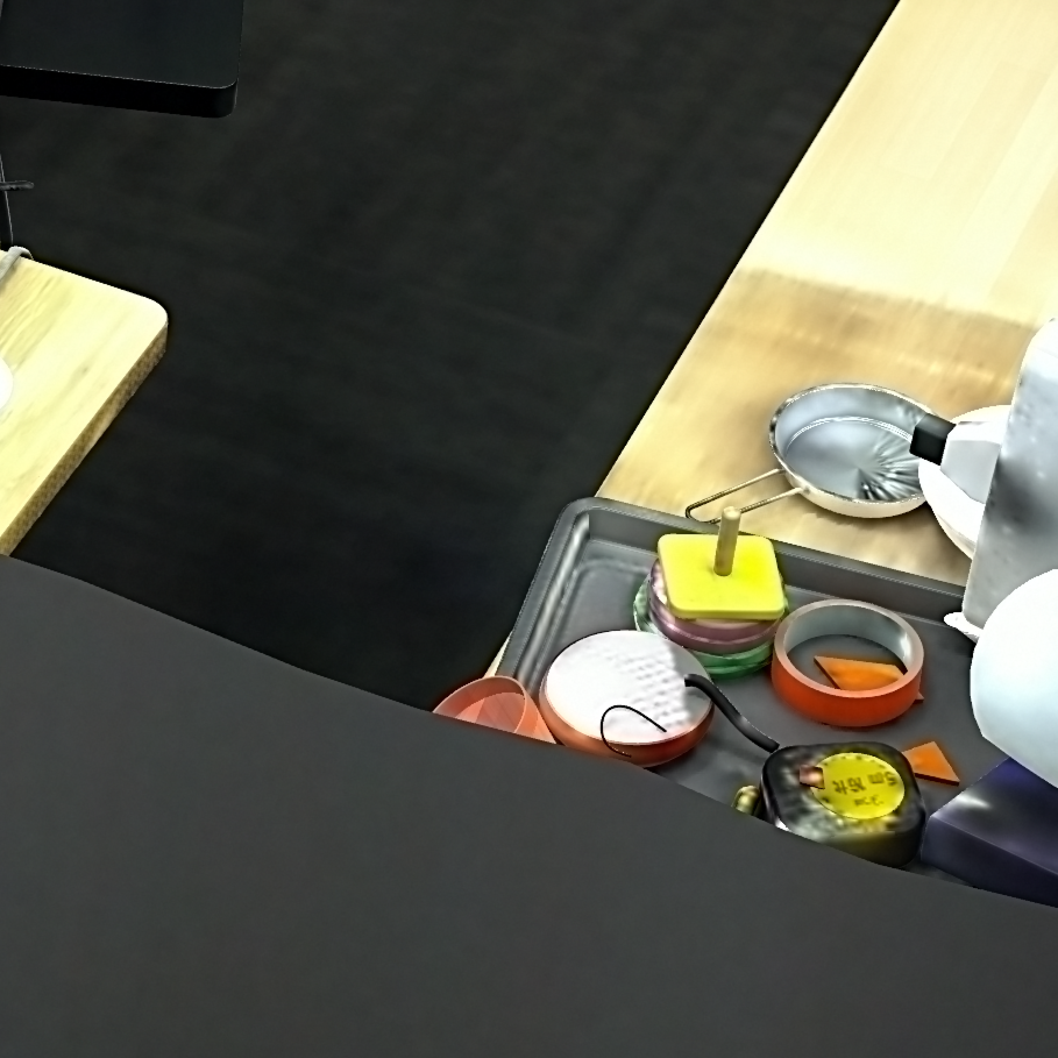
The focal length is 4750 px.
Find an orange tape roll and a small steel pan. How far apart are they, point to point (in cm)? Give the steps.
Orange tape roll: pixel (846, 612), depth: about 290.0 cm
Small steel pan: pixel (846, 451), depth: about 305.2 cm
Gap across the image: about 10.4 cm
Depth gap = 305.2 - 290.0 = 15.2 cm
Total distance = sqrt(gap across the image^2 + depth gap^2) = sqrt(10.4^2 + 15.2^2) = 18.4 cm
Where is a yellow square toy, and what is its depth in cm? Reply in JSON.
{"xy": [717, 569], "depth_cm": 285.8}
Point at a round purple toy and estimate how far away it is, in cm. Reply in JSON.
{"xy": [688, 632], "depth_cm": 284.9}
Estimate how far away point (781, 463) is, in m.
3.002
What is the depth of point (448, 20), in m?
4.657
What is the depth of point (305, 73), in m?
4.565
